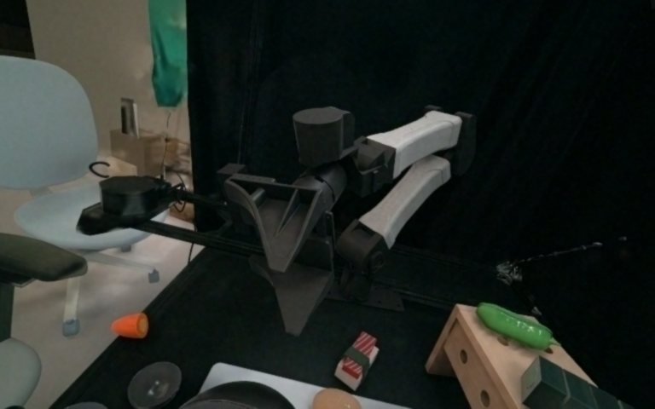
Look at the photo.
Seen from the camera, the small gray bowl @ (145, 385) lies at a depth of 33 cm.
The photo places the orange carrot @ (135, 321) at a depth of 37 cm.
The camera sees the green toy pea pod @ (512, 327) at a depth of 34 cm.
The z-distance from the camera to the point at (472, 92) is 63 cm.
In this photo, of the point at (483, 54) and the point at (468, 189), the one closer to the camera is the point at (483, 54).
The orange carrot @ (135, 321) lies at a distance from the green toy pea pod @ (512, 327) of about 48 cm.
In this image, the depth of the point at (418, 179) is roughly 52 cm.
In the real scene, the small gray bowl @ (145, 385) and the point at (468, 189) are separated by 71 cm, point to point.
